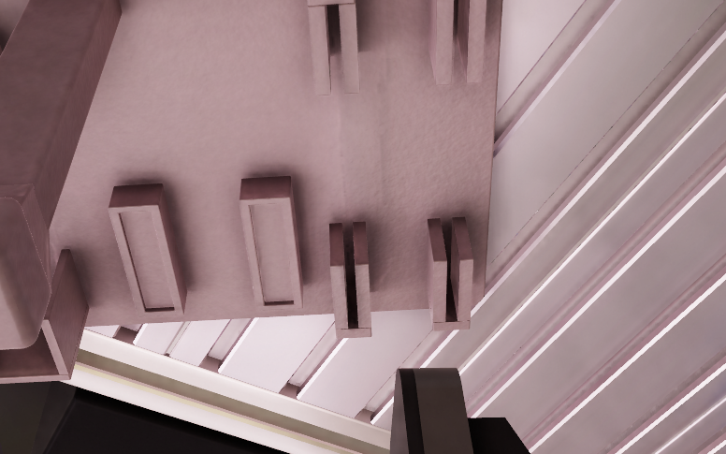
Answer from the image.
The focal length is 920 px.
### More than 70 cm between the camera and pixel (x=481, y=140)?
no

### Find the depth of pixel (x=76, y=1).
26.9 cm

### From where this photo was taken, how far away is pixel (x=102, y=1)?
26.9 cm

### Please report the distance between the lens and pixel (x=346, y=330).
35.6 cm

### In this image, is pixel (x=242, y=281) over 30 cm away from the camera?
yes

### How far away from the viewer does pixel (x=445, y=118) sit?
32.3 cm

